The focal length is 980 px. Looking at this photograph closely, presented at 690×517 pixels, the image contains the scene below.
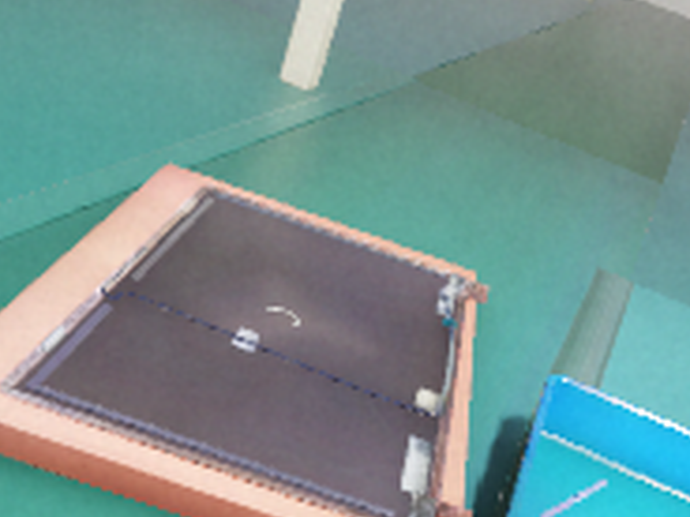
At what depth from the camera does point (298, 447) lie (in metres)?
0.516

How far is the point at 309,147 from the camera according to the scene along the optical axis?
106.6cm

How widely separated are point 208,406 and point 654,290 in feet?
1.992

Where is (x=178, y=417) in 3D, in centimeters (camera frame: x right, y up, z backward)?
(-8.7, -8.4, -50.8)

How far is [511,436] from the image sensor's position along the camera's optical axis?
2.097 feet

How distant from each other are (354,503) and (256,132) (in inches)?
24.44

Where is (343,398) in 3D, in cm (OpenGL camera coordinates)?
(-0.1, -8.4, -57.6)

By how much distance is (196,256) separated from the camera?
69.0 centimetres

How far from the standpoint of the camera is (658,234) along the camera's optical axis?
118.2cm

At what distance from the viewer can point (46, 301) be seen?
577 mm

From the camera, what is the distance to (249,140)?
39.92 inches

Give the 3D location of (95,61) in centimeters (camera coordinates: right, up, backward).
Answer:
(-26.7, 20.9, -109.2)

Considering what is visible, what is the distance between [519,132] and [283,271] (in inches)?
32.01

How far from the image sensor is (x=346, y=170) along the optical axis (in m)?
1.037

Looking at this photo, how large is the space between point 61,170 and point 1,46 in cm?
30.4

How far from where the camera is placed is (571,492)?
586 mm
